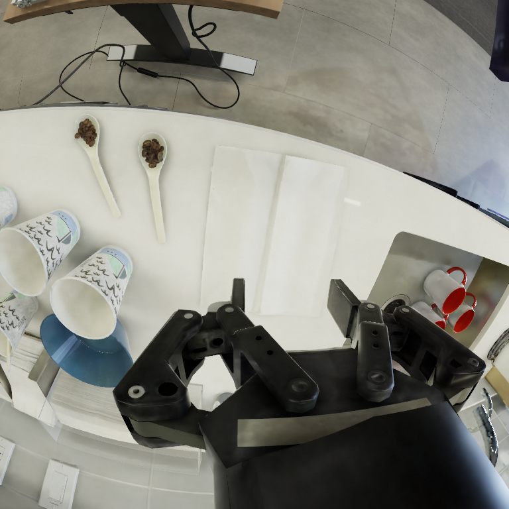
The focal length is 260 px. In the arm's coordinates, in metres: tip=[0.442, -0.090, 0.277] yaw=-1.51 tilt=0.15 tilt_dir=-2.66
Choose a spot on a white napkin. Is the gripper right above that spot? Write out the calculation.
White napkin: at (265, 244)
Going straight down, the gripper lands at: (256, 209)
Gap right in the image ≈ 0.014 m
Gap up in the image ≈ -0.048 m
Image right, in the arm's axes = (cos(yaw), sin(yaw)) = (cos(-1.51), sin(-1.51)) = (0.061, -0.998)
Image up, in the arm's axes = (-sin(yaw), cos(yaw)) = (0.998, 0.061)
Move = gap right * image right + gap up * image up = 0.014 * (0.061, -0.998) + (-0.048) * (0.998, 0.061) = (-0.047, -0.017) m
New position = tip + move = (0.442, -0.090) + (-0.047, -0.017) = (0.395, -0.107) m
Length of the move = sqrt((-0.047)^2 + (-0.017)^2) = 0.050 m
Lined up (within 0.02 m)? 0.050 >= 0.02, so no
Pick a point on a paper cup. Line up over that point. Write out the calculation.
Paper cup: at (85, 306)
Going straight down, the gripper lands at: (256, 209)
Gap right in the image ≈ -0.232 m
Gap up in the image ≈ -0.104 m
Image right, in the arm's axes = (cos(yaw), sin(yaw)) = (cos(-1.51), sin(-1.51)) = (0.061, -0.998)
Image up, in the arm's axes = (-sin(yaw), cos(yaw)) = (0.998, 0.061)
Move = gap right * image right + gap up * image up = -0.232 * (0.061, -0.998) + (-0.104) * (0.998, 0.061) = (-0.118, 0.225) m
New position = tip + move = (0.442, -0.090) + (-0.118, 0.225) = (0.324, 0.135) m
Length of the move = sqrt((-0.118)^2 + 0.225^2) = 0.254 m
Lined up before the move (within 0.02 m)? 0.254 >= 0.02, so no
